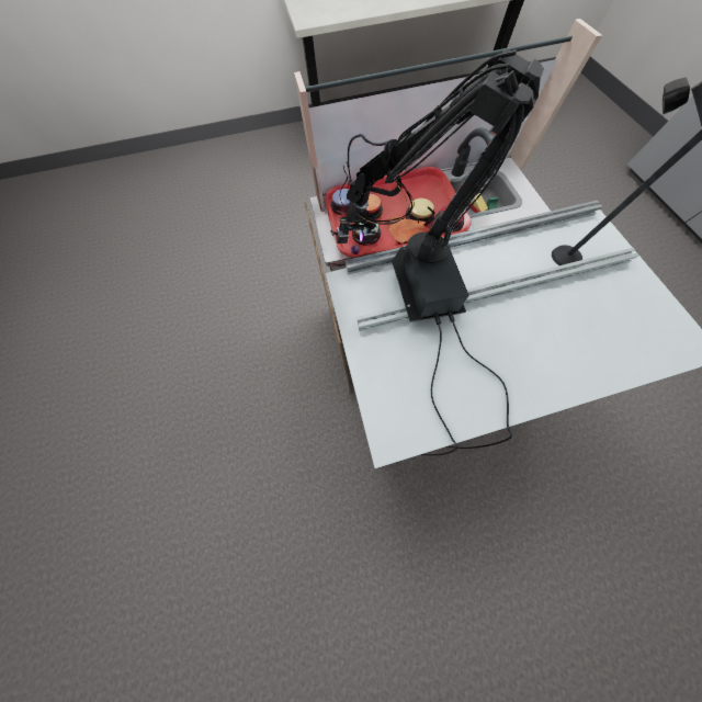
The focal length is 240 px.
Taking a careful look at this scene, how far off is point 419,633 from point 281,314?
1.62 metres

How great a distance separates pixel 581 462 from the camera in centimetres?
116.4

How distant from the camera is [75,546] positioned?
1123 millimetres

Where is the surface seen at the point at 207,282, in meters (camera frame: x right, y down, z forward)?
(-0.954, -0.457, 1.621)

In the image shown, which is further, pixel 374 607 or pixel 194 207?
pixel 194 207

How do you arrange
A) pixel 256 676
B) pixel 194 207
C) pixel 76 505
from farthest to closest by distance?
pixel 194 207
pixel 76 505
pixel 256 676

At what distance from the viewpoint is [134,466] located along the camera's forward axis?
4.050 ft

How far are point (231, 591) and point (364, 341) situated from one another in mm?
1258

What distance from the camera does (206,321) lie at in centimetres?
151.5

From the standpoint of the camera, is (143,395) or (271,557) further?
(143,395)

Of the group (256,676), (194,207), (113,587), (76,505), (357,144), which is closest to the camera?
(357,144)

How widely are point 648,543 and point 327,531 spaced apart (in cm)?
138.8

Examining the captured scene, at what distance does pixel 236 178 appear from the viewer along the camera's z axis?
1.98 metres

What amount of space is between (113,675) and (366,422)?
154.2cm

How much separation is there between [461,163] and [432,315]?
1.874 feet

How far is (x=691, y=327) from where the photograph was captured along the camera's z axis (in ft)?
2.00

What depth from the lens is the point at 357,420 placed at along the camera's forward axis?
1.27 meters

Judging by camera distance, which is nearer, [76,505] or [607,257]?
[607,257]

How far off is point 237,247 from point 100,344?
1034 mm

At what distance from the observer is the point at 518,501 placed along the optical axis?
1118 millimetres

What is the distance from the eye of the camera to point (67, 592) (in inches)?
41.87

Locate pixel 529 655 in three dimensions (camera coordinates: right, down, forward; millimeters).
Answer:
(688, 1175, 939)

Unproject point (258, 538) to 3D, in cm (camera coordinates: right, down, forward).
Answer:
(-42.2, 85.1, 110.7)
